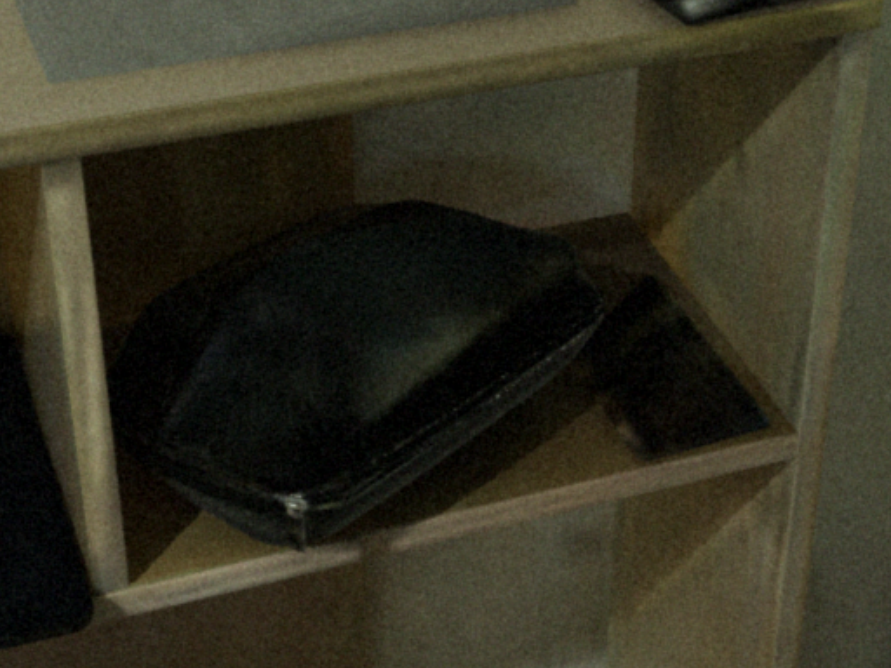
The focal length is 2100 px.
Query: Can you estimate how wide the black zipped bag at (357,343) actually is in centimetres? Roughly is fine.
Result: Around 23 cm across.
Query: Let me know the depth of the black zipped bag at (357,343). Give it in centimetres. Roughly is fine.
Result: The black zipped bag at (357,343) sits about 106 cm away.
